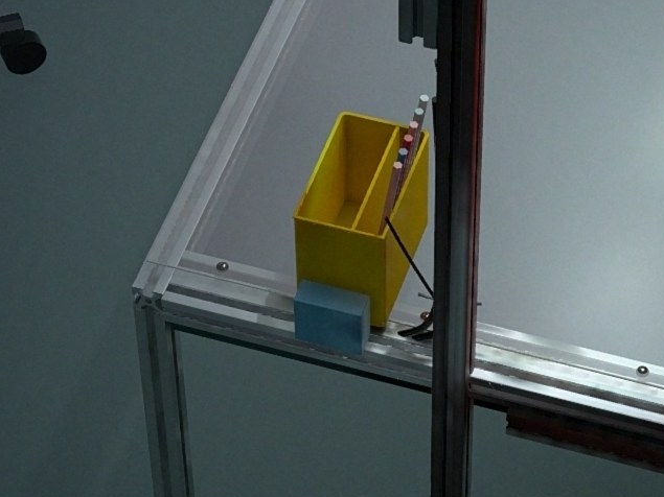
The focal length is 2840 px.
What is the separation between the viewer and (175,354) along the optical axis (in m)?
2.557

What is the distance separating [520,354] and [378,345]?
12.1 cm

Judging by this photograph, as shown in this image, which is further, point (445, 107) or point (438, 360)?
point (438, 360)

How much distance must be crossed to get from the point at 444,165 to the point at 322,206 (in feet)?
0.895

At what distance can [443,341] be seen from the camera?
234.1cm

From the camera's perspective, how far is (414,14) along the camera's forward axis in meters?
2.073

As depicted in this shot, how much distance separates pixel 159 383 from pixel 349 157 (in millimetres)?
286

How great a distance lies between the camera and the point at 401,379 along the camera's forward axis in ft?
7.961

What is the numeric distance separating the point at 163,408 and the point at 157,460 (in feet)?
0.278

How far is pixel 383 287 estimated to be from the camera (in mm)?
2380

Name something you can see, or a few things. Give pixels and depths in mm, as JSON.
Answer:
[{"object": "small carton", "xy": [312, 317], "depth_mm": 2390}]

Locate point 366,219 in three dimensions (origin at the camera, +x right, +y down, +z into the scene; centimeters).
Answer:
(2.9, -2.4, 237.6)

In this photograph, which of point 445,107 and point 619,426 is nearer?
point 445,107

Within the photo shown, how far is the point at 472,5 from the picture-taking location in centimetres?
203.9

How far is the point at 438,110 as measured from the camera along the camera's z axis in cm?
213.3

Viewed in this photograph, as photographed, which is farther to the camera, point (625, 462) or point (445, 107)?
point (625, 462)

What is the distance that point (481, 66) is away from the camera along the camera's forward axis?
211.2 centimetres

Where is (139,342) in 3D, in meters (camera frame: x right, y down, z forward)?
(-0.170, 0.084, 2.521)
